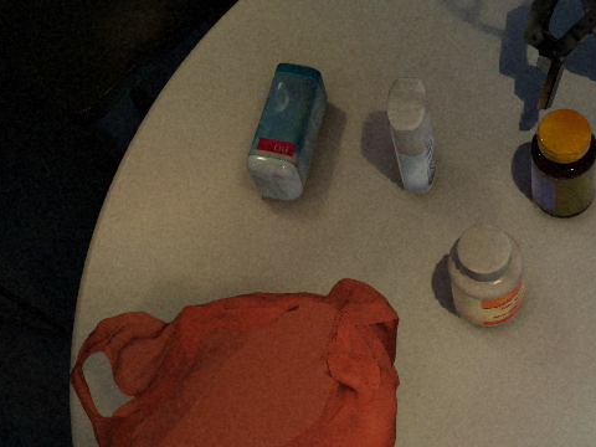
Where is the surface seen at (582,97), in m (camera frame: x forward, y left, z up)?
(1.307, -0.234, 0.103)

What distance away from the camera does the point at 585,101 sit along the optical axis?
4.281ft

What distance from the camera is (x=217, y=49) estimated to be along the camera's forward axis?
4.516ft

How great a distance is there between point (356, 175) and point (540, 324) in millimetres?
197

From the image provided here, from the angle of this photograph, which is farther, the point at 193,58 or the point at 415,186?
the point at 193,58

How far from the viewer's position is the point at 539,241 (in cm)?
126.2

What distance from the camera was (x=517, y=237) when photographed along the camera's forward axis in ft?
4.154

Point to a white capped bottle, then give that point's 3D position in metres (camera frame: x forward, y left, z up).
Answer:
(469, 292), at (1.177, -0.127, -0.051)

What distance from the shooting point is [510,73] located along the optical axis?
132.5 centimetres

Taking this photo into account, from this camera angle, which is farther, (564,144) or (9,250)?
(9,250)

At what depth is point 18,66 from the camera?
1458 millimetres

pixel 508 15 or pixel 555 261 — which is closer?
pixel 555 261

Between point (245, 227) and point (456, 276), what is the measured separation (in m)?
0.206

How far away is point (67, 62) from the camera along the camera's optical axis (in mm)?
1450

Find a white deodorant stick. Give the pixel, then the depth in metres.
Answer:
(420, 181), 1.270 metres

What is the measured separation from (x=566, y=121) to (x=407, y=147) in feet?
0.399

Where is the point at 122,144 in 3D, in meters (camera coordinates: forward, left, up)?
(2.427, 0.267, 0.120)

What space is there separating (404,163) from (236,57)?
210 mm

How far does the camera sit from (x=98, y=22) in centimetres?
146.2
